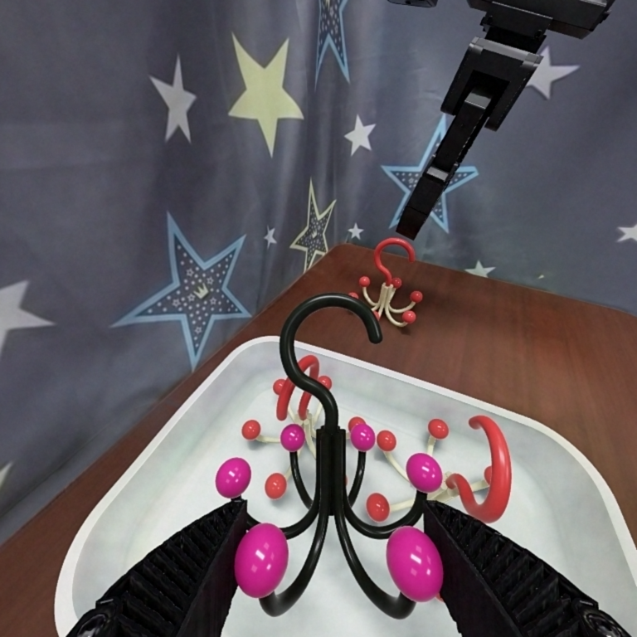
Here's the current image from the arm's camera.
**Give me the depth of the point at (x=528, y=476). I need it in cm.**
23.2

**In the actual world, the black hook at (x=265, y=540) is how far from the point at (x=401, y=406) (cm)?**
22.4

**Estimate the camera's range to the black hook at (x=265, y=540). I need it in cm.**
8.5

**The point at (x=69, y=576) or the point at (x=494, y=41), which one's closer?**
point at (x=69, y=576)

**How far into the scene is the point at (x=23, y=625), counting from the camera (cm)?**
17.8

